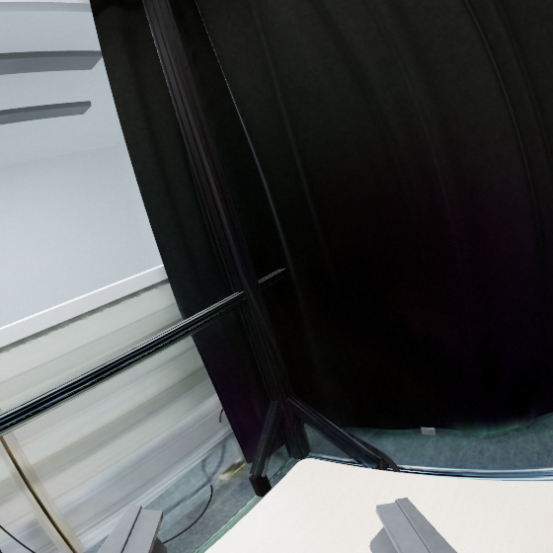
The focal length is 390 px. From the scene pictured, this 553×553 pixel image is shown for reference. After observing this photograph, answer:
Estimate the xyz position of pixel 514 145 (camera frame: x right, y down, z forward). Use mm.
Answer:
(703, -361, 953)

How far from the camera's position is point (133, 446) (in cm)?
123.5

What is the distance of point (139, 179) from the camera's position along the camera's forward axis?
126.9 centimetres

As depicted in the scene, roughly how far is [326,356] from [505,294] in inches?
28.43

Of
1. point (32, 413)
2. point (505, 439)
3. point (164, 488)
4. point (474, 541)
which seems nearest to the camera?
point (474, 541)

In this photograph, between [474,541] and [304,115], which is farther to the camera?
[304,115]

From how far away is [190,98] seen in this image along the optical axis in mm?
1159

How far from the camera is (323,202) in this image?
129.8 centimetres

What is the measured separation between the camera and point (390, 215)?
4.011 feet

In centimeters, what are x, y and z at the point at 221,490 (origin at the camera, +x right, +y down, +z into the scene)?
(-20.4, 86.5, 141.1)

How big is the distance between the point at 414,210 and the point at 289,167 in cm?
47.8

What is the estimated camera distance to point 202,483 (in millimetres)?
1404

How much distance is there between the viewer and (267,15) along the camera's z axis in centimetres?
115.1

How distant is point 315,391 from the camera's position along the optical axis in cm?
166.6

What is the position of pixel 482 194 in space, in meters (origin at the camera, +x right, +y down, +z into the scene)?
(0.617, -0.232, 1.040)

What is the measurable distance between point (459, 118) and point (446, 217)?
302 millimetres

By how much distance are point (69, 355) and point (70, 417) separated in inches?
7.99

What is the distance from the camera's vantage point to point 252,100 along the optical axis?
1.329 m

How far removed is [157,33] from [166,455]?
5.009 ft

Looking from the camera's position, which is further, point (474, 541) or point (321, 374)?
point (321, 374)

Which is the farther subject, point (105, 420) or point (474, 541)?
point (105, 420)

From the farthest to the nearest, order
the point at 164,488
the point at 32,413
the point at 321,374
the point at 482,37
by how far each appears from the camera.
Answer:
the point at 321,374, the point at 164,488, the point at 482,37, the point at 32,413

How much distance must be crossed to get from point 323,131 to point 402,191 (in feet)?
1.052
